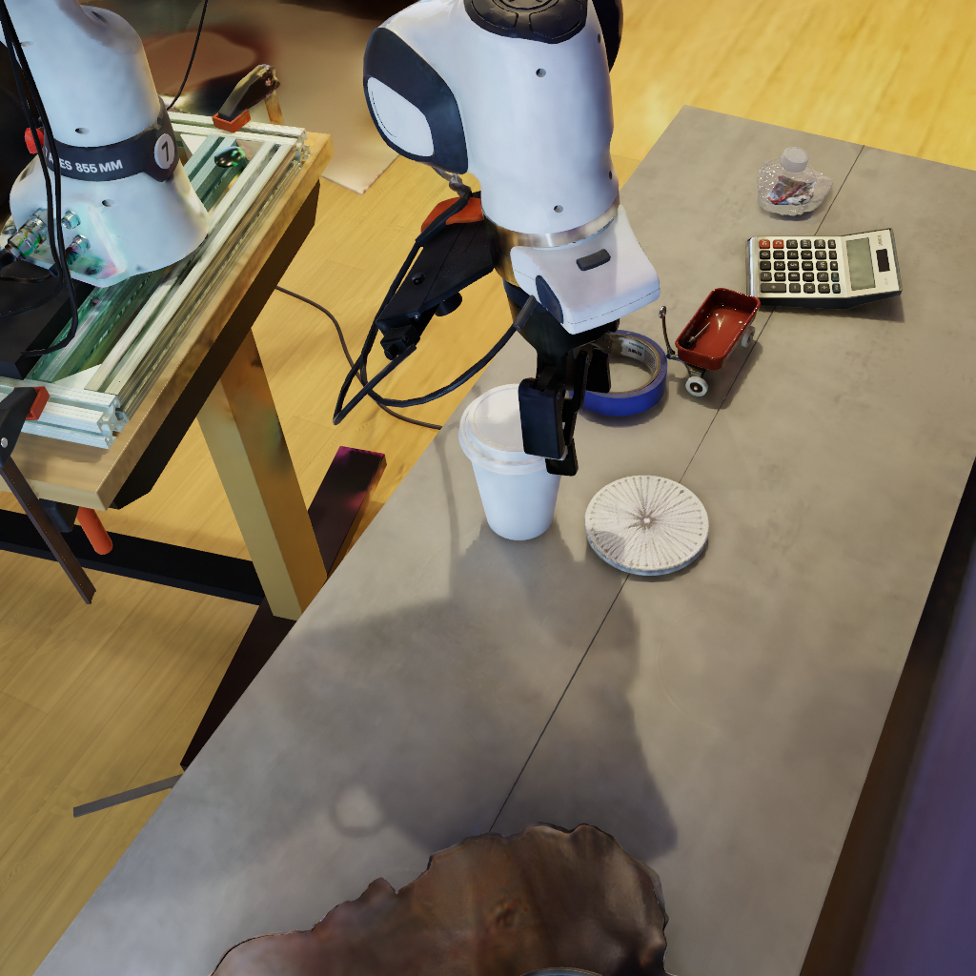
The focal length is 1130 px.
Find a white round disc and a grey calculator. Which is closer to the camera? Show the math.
White round disc: pixel (639, 514), depth ≈ 95.4 cm
Grey calculator: pixel (792, 274), depth ≈ 113.7 cm
Depths: 95.4 < 113.7
Closer to the camera: white round disc
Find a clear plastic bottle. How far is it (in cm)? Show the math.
Location: (772, 178)
Edge pixels: (755, 180), (826, 195)
Apparent size = √((826 − 755)² + (195 − 180)²) = 73 px
True size ≈ 8.1 cm
Depth = focal length × true size ÷ apparent size = 1130 × 8.1 ÷ 73 = 125.4 cm
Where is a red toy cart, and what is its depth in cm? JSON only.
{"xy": [715, 350], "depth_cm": 105.7}
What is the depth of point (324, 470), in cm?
204.1
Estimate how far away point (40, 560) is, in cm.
193.7
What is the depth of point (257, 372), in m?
1.386
